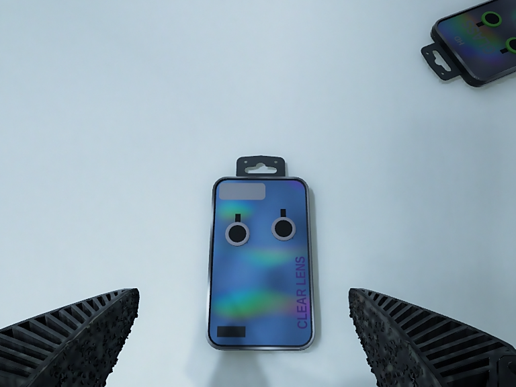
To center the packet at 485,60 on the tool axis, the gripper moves 6.0 in to the right and 3.8 in up.
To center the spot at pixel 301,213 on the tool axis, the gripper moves 1.1 in to the right and 0.4 in up.
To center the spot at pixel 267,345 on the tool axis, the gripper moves 0.4 in to the right and 1.7 in down.
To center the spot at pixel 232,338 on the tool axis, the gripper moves 0.3 in to the left and 1.6 in down.
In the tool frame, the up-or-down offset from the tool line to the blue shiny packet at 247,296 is 1.0 in down.
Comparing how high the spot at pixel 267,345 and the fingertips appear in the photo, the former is lower.
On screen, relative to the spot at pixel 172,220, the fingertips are lower.
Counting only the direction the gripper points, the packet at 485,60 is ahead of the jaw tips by 4.6 in.
